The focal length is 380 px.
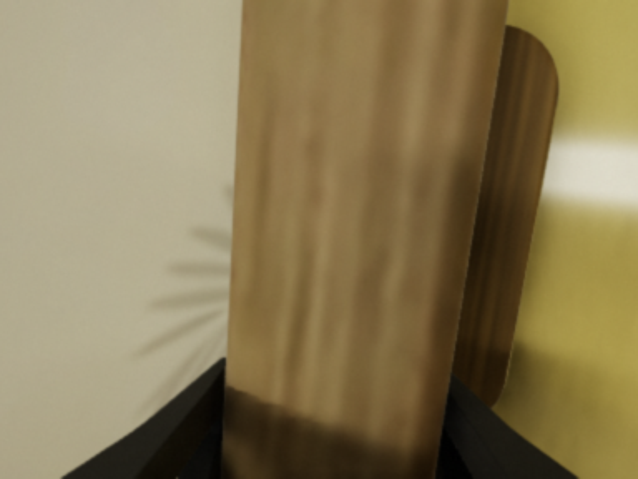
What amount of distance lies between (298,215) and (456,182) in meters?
0.031

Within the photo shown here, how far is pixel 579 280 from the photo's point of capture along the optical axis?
0.392ft

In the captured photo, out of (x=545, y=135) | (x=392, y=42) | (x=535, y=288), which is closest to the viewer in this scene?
(x=392, y=42)

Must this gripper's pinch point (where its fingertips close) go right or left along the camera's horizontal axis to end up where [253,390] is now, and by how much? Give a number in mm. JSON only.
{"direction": "left", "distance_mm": 18}

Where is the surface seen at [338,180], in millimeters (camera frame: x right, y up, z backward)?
(4, 11, -74)

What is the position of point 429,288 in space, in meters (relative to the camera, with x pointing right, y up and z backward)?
(0.021, -0.009, -0.072)

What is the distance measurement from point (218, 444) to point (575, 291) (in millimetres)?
116

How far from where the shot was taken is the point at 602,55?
112mm

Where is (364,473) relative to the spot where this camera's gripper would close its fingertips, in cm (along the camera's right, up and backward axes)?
(0.7, -1.3, 2.4)

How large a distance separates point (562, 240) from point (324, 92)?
0.319ft

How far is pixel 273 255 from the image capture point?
8.1 cm

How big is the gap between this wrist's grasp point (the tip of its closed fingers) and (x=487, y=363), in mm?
54

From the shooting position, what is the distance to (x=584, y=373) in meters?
0.120

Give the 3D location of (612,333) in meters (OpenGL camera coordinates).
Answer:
(0.093, -0.030, -0.115)

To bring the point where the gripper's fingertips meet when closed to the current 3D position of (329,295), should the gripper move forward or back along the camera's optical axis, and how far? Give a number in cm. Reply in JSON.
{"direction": "back", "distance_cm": 2.7}

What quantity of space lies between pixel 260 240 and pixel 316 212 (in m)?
0.014

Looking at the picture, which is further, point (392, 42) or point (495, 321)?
point (495, 321)

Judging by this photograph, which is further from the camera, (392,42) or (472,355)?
(472,355)

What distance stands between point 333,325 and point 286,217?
0.079ft

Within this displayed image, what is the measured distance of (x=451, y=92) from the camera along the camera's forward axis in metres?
0.066

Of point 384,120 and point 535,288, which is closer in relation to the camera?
point 384,120

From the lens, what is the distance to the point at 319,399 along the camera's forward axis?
0.083 metres

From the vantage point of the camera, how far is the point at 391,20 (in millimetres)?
67

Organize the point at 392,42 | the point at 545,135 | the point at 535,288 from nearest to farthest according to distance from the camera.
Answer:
the point at 392,42 → the point at 545,135 → the point at 535,288

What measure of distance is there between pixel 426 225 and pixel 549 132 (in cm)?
6.4

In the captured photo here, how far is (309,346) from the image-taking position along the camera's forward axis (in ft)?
0.268

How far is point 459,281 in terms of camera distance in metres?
0.071
